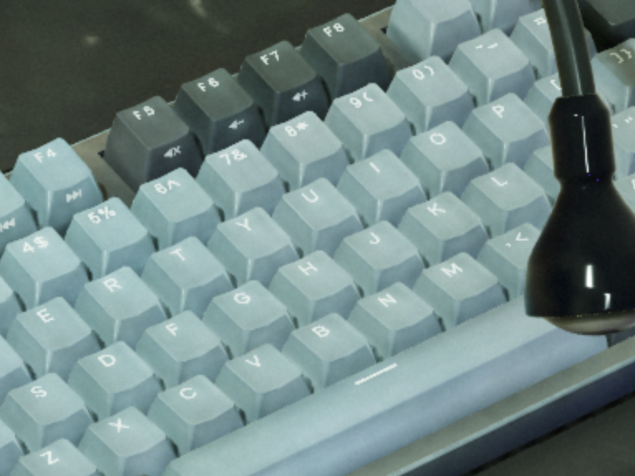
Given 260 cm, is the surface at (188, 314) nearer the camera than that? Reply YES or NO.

YES

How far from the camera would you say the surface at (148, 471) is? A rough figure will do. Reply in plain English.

The photo places the surface at (148, 471) at a depth of 115 cm.

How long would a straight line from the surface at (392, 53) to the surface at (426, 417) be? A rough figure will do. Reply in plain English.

As the crow flies, the surface at (392, 53) to the surface at (426, 417) is 13 cm.

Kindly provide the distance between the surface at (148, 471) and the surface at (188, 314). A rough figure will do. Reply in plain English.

As the crow flies, the surface at (148, 471) to the surface at (188, 314) is 5 cm.

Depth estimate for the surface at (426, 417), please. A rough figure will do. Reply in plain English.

The depth of the surface at (426, 417) is 117 cm.

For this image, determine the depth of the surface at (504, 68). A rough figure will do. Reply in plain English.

The range from the camera to the surface at (504, 68) is 124 cm.

